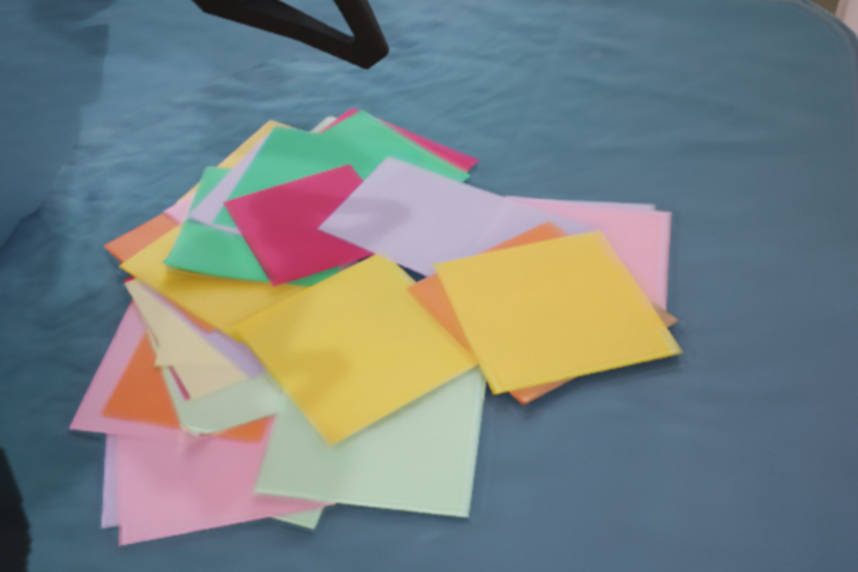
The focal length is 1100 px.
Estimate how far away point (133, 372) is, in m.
0.489
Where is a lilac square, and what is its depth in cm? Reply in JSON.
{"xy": [398, 212], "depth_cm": 55.9}
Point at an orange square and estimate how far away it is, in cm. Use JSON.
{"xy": [427, 299], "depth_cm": 51.0}
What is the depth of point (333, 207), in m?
0.564
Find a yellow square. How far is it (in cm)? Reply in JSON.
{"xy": [543, 316], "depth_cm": 49.9}
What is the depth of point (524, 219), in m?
0.554
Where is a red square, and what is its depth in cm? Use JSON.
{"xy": [306, 252], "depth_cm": 53.9}
